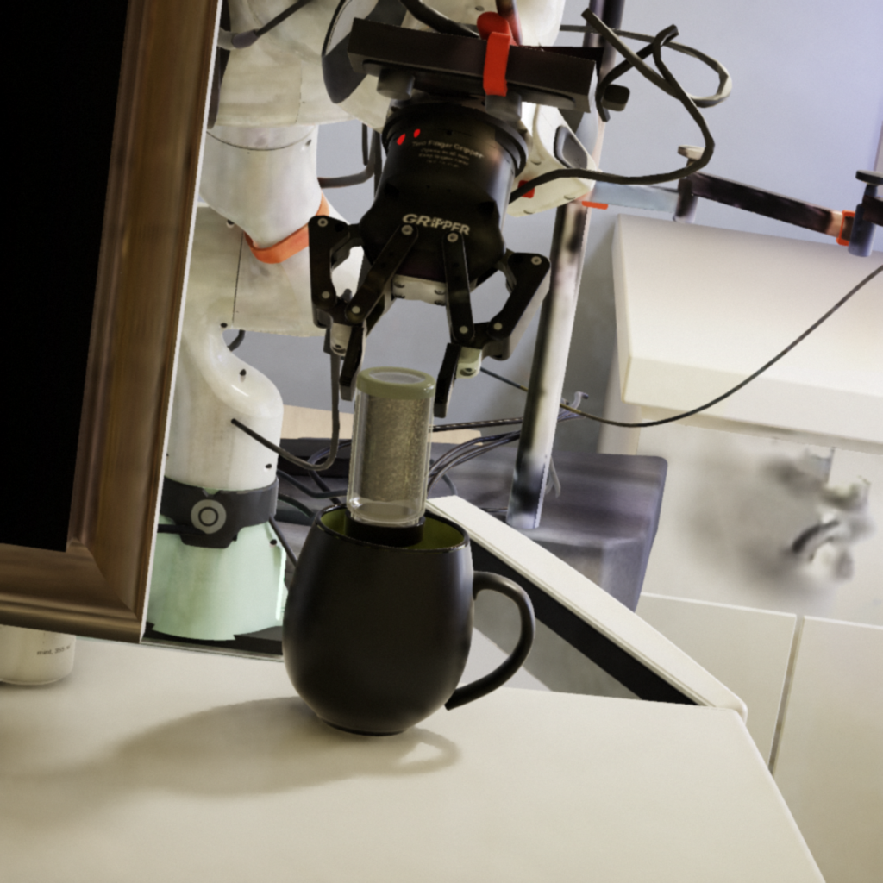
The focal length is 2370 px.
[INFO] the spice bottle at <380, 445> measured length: 9 centimetres
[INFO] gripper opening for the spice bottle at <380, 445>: 4 centimetres
